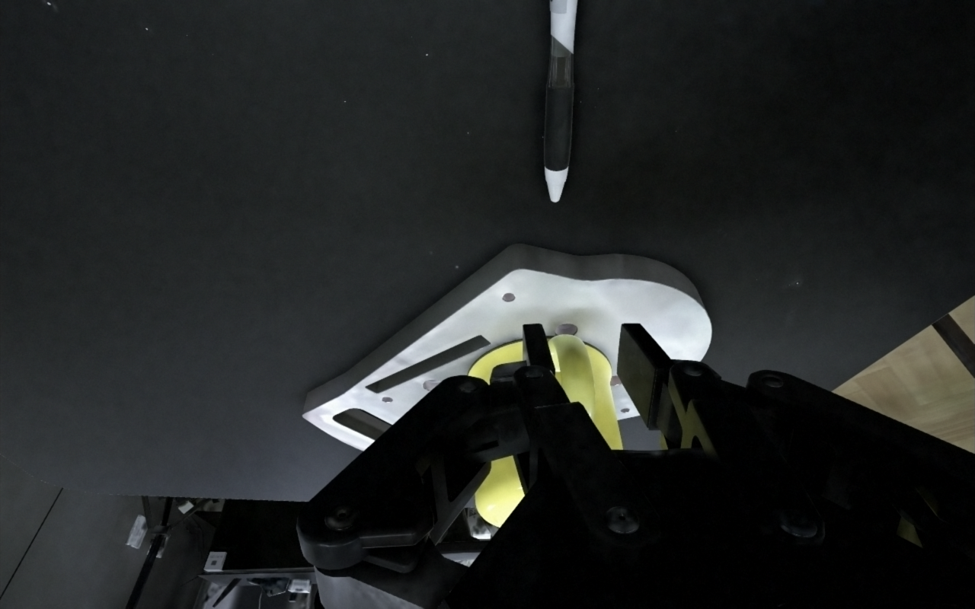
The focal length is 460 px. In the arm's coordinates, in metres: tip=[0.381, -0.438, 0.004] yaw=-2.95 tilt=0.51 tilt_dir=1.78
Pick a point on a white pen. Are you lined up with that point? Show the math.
White pen: at (558, 51)
Going straight down, the gripper lands at: (552, 210)
Offset right in the image ≈ -0.006 m
Offset up in the image ≈ 0.076 m
Image right, in the arm's axes = (cos(yaw), sin(yaw)) = (cos(-2.95), sin(-2.95)) = (-0.982, -0.190)
Image up, in the arm's axes = (-sin(yaw), cos(yaw)) = (0.190, -0.982)
Move = offset right · image right + offset up · image up = -0.006 · (-0.982, -0.190) + 0.076 · (0.190, -0.982) = (0.020, -0.073) m
New position = tip + move = (0.381, -0.438) + (0.020, -0.073) = (0.401, -0.511) m
Distance to move = √(0.020² + (-0.073)²) = 0.076 m
Lined up (within 0.02 m)? 0.076 ≥ 0.02, so no
